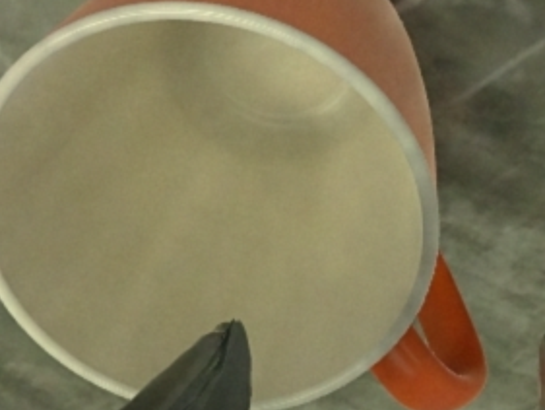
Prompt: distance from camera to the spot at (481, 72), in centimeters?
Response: Close to 26.1 centimeters.

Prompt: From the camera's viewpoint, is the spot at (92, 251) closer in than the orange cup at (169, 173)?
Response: Yes

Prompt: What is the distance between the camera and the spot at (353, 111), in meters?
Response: Approximately 0.261 meters.

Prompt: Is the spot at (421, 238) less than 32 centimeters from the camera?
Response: Yes

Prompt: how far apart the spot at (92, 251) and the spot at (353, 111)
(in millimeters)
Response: About 83 millimeters.

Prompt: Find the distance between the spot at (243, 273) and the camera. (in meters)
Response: Around 0.231 meters.

